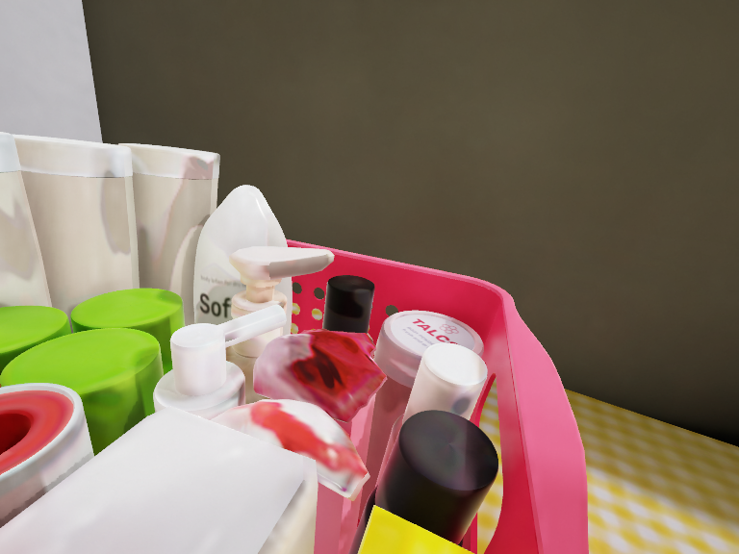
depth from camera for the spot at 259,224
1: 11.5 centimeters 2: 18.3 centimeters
2: 18.3 centimeters
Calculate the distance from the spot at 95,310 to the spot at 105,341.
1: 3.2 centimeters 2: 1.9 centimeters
1: 3.2 centimeters
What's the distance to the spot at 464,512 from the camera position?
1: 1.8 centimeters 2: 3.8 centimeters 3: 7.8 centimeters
3: 7.8 centimeters
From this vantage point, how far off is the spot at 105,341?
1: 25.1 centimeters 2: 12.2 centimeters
2: 12.2 centimeters
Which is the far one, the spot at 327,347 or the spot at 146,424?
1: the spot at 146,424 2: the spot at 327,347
2: the spot at 327,347
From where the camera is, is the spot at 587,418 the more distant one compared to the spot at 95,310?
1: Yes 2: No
1: Yes
